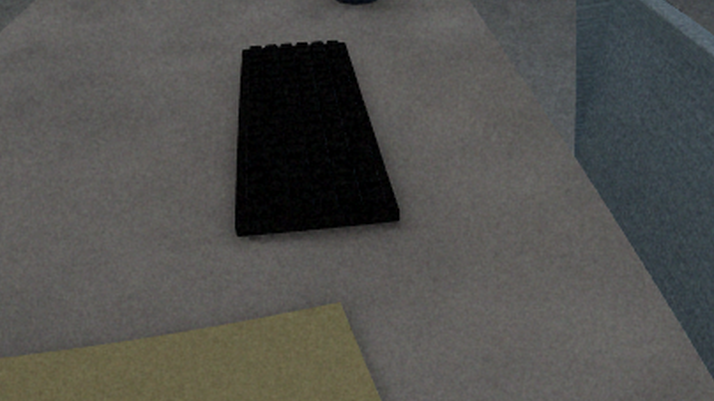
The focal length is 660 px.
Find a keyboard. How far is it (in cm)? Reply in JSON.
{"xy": [319, 147], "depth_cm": 58.4}
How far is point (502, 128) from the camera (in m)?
0.666
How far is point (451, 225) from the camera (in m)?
0.522
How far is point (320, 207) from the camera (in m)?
0.513
